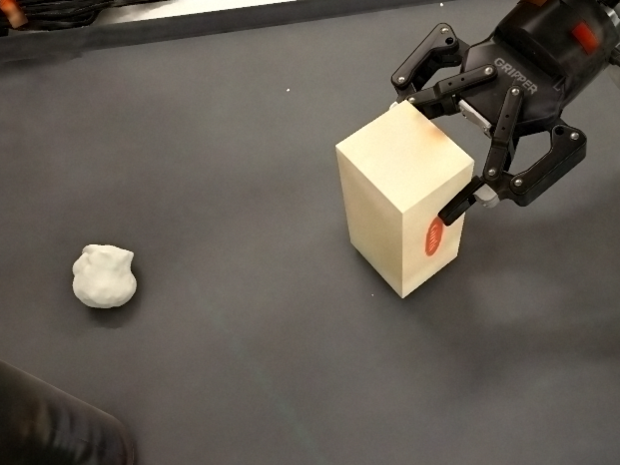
Is the cream box at (380, 209) less than 23 cm out from the lens? (Y/N)
Answer:
N.
Which one is more distant from the lens: the spot at (385, 265) or the spot at (121, 83)?
Answer:
The spot at (121, 83).
Tell me which of the spot at (269, 155) and the spot at (186, 352) sits nearer to the lens.
Answer:
The spot at (186, 352).
what is distance of the spot at (416, 141) to the camera
Give it in cm.
Answer:
38.3 cm.
Could you estimate how far the spot at (63, 66) is from the camera in cm?
Answer:
65.1 cm.
Distance of the spot at (553, 341) from the lens in cm?
Answer:
45.1 cm.
What distance is there between the spot at (121, 83) and the spot at (416, 141) in cm?
Answer:
36.9 cm.
